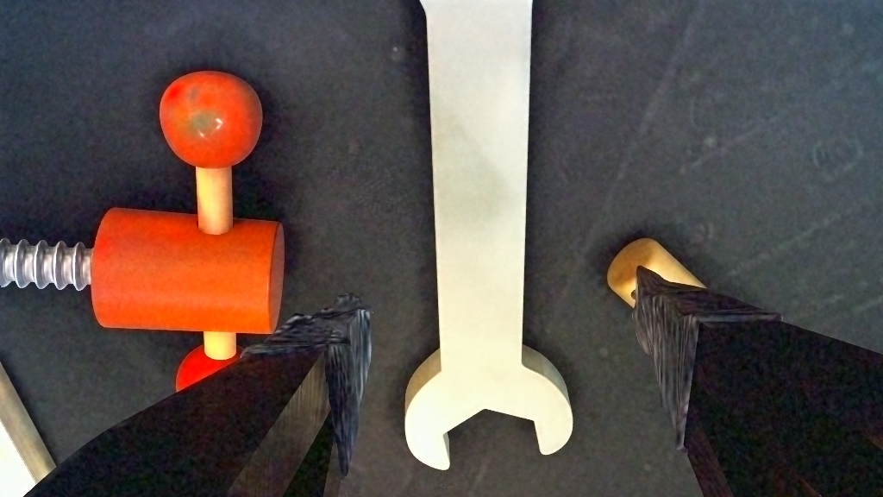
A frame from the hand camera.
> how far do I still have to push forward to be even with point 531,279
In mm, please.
about 50 mm
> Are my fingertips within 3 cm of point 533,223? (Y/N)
N
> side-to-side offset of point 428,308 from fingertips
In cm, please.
1.3 cm to the left
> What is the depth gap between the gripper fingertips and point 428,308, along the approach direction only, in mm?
about 50 mm
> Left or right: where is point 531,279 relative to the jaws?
right
